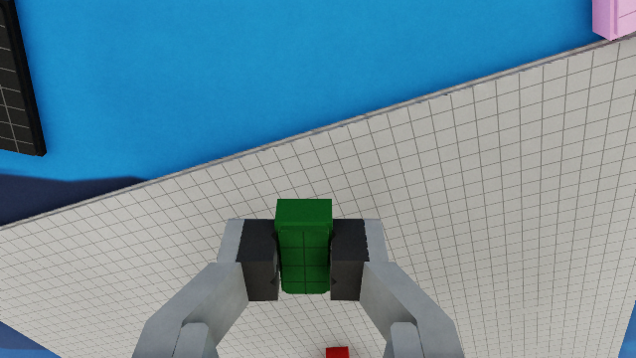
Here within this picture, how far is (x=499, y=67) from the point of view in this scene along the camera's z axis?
13.4cm

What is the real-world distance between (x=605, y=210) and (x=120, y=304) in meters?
0.269

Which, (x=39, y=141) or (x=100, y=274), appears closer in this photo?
(x=39, y=141)

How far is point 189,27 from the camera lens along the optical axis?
12.6cm

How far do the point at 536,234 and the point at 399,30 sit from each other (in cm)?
12.6

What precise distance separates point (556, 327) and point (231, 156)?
0.769 feet

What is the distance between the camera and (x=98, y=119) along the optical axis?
149 millimetres

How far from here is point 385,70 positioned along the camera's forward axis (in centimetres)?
13.5

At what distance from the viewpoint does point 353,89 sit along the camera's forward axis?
0.140m

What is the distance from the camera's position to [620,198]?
16.7 cm

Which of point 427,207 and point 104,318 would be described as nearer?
point 427,207

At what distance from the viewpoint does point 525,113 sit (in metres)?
0.141

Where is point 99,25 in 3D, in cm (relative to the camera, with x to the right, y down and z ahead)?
(-7.5, -5.3, 12.5)

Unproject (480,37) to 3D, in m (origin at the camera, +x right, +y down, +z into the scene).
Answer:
(0.056, -0.049, 0.127)

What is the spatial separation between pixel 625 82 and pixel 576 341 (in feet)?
0.648

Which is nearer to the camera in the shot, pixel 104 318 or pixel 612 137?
pixel 612 137

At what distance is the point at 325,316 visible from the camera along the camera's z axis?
23.2 centimetres
